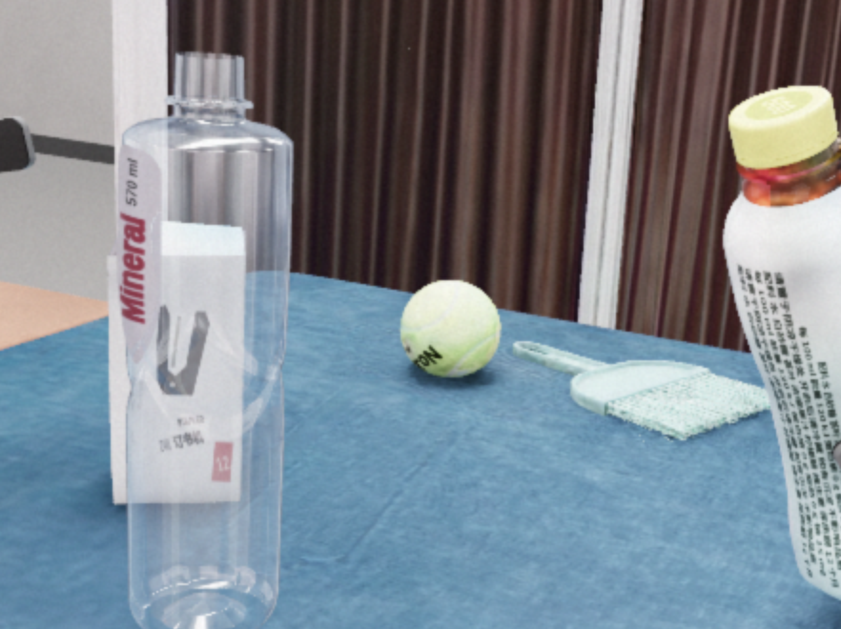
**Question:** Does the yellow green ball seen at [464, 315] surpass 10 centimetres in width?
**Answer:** No

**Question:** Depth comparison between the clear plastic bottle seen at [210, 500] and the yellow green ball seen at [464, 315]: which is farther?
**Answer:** The farther one is the yellow green ball.

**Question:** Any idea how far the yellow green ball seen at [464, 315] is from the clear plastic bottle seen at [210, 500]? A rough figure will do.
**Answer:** Straight line: 37 centimetres.

